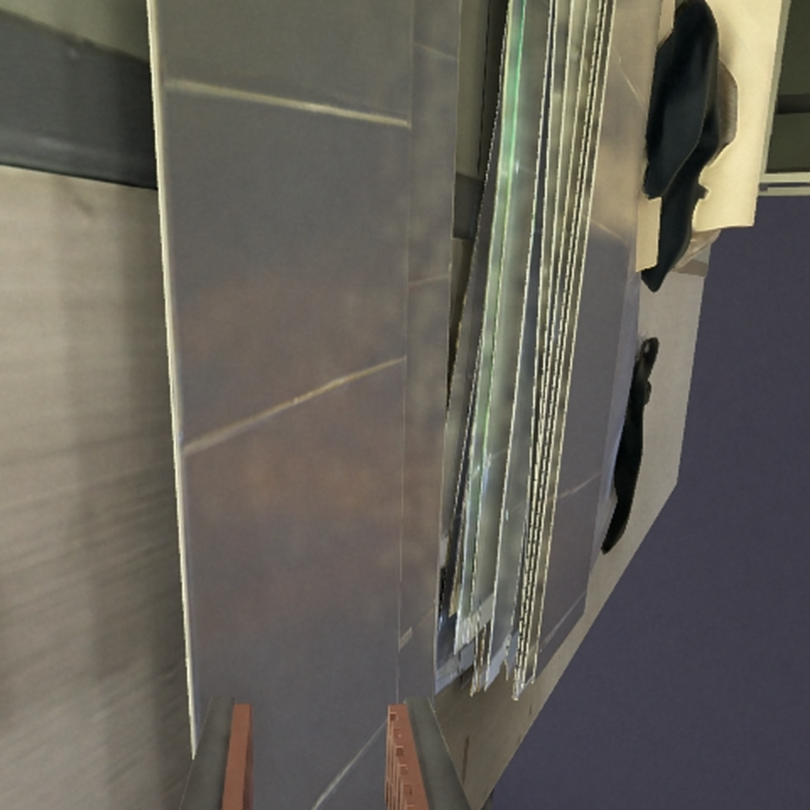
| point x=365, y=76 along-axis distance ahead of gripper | 0.08 m |
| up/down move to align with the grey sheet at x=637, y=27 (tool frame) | 0.16 m up |
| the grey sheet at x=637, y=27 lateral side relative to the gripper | right |
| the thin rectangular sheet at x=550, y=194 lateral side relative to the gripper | right |
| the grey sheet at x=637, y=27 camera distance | 0.32 m |
